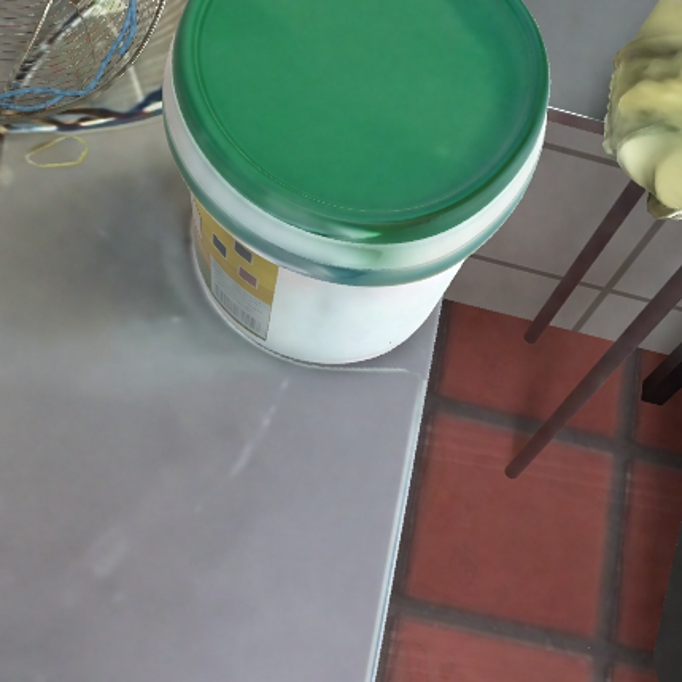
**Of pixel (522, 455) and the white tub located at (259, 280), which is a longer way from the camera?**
pixel (522, 455)

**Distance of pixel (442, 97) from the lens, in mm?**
464 millimeters

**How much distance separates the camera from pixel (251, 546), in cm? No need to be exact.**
52 centimeters

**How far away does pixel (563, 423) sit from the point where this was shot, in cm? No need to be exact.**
132 centimeters

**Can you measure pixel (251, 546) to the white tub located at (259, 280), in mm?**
118 millimeters

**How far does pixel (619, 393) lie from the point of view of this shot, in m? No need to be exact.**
1.58 meters

